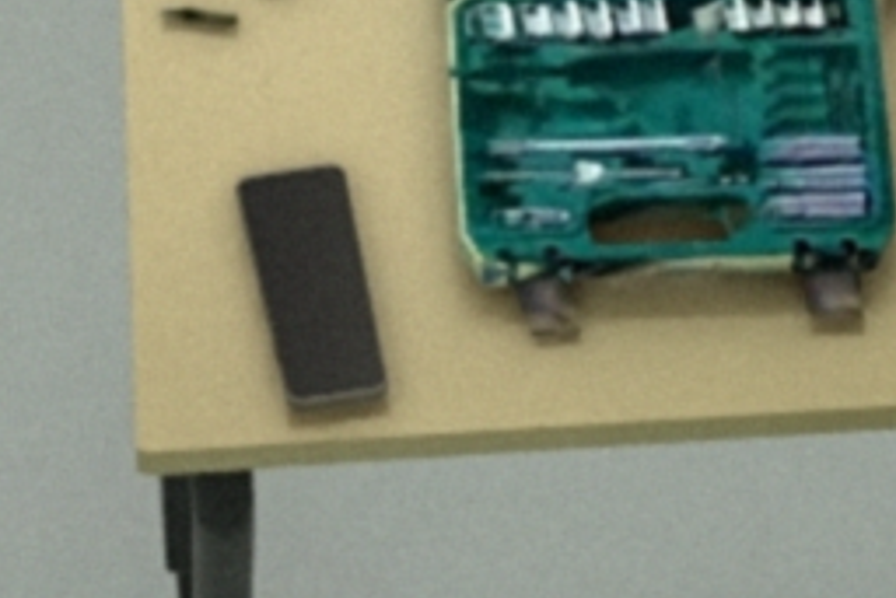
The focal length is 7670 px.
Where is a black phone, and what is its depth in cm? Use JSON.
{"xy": [316, 309], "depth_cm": 434.8}
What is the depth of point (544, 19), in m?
4.447
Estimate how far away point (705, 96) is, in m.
4.431
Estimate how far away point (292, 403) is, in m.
4.315
